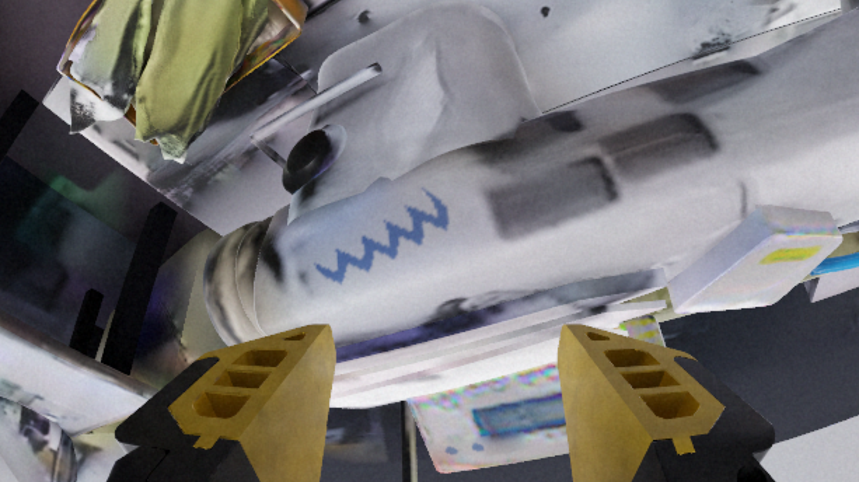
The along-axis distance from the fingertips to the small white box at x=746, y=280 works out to 2.2 in.
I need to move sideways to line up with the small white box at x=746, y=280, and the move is 5.2 in to the right.
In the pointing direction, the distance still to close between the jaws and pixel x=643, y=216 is 2.5 in.
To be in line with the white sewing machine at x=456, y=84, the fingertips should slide 0.2 in to the right.
